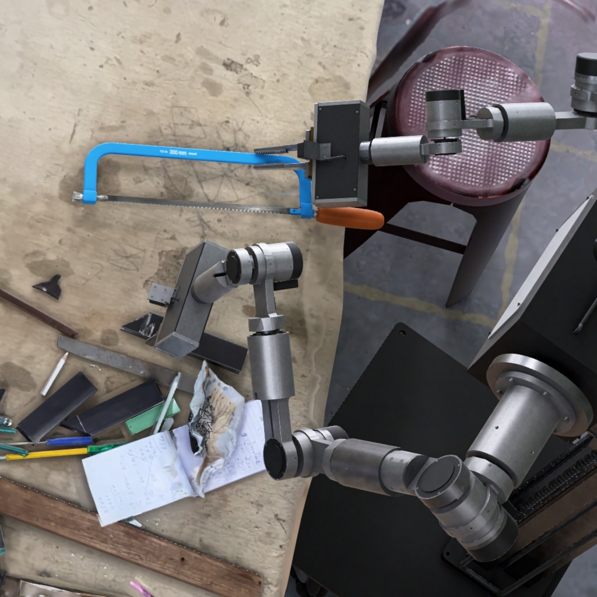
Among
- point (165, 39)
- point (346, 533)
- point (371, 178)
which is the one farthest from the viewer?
point (371, 178)

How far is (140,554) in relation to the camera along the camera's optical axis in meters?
3.242

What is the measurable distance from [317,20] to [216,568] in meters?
0.948

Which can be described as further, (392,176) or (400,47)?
(400,47)

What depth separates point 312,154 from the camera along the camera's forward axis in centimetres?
340.5

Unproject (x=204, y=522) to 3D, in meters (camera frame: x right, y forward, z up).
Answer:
(-0.140, 3.297, -0.335)

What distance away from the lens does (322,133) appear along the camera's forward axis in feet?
11.226

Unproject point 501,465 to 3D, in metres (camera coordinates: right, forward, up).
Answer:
(0.268, 2.896, -0.220)

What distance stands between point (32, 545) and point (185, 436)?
28.6 centimetres

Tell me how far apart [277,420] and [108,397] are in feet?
1.174

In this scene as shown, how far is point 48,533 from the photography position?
3.233m

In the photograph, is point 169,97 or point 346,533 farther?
point 346,533

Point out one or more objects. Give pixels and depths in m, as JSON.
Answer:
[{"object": "flat grey metal strip", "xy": [186, 383], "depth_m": 3.358}, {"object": "blue hacksaw", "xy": [377, 218], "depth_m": 3.475}, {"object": "long wooden batten", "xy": [66, 527], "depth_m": 3.229}, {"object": "crumpled torn packet", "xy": [211, 430], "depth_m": 3.320}, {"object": "white notepad", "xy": [136, 469], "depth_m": 3.274}]

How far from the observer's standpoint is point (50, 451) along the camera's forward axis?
326.5 centimetres

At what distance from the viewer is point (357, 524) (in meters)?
3.867

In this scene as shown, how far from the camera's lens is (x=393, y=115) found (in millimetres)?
4007

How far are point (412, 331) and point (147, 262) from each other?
75.6 centimetres

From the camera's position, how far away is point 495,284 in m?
4.473
